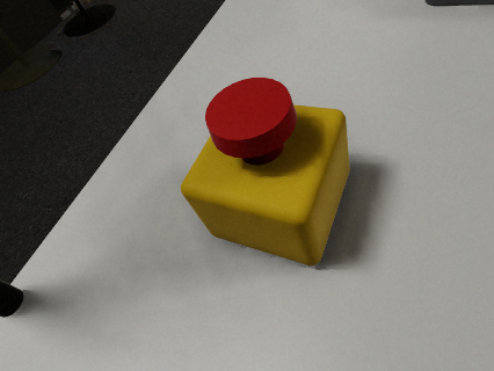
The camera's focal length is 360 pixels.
Looking at this photo, what's the depth of the stop button box at 247,165? Use a full sentence.
The camera is separated from the stop button box at 247,165 by 17.9 cm.
Width of the stop button box at 247,165 please. Use a full sentence.
From the image, the width of the stop button box at 247,165 is estimated at 8.1 cm.
